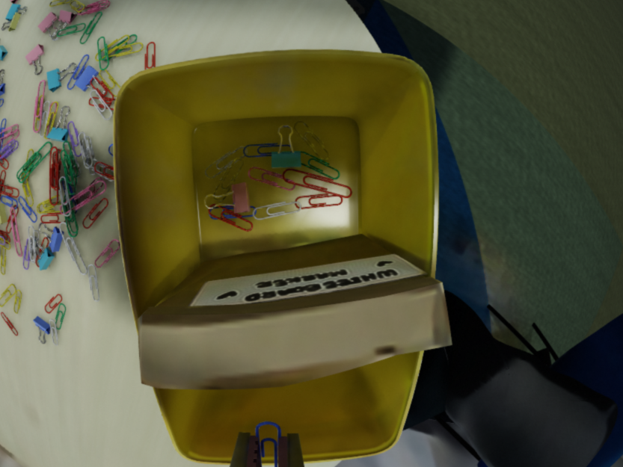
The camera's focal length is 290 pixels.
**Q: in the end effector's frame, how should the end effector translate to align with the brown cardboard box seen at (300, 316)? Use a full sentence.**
To line the gripper up with the brown cardboard box seen at (300, 316), it should move 1.1 cm right and 4.8 cm up.

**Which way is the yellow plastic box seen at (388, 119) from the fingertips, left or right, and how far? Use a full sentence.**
The horizontal offset in the image from the tool tip to the yellow plastic box seen at (388, 119) is 6.2 cm right.

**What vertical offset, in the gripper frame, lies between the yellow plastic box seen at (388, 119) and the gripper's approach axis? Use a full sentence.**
For the arm to point straight at the yellow plastic box seen at (388, 119), its up/down shift in the gripper's own frame is 13.0 cm up.

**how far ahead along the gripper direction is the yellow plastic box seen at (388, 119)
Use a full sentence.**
The approach depth from the fingertips to the yellow plastic box seen at (388, 119) is about 8.2 cm.

